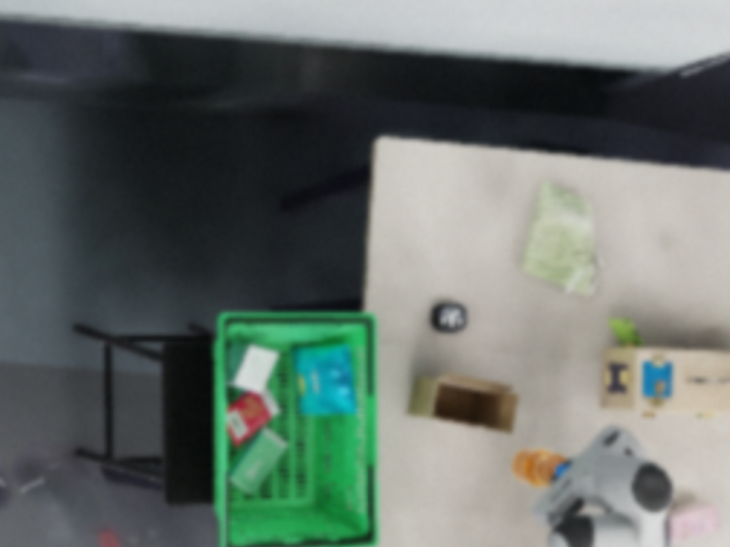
Input: For the surface at (204, 218) and the blue packet at (322, 386), which is farther from the camera?
Output: The surface at (204, 218)
Input: Can you tell how far the black stool at (192, 441) is from the camera? [m]
Output: About 2.46 meters
Input: What distance is the light green cloth at (563, 238) from the camera at? [m]
Output: About 2.60 meters
Input: Has the surface at (126, 487) got more than 2 meters of space between it and the camera? Answer yes or no.
Output: Yes
Input: Find the distance between the green basket at (346, 464) and the camera. [m]
Output: About 2.43 meters
Input: which is nearer, the wooden latch toy box at (714, 380) or the surface at (343, 290)
Output: The wooden latch toy box at (714, 380)
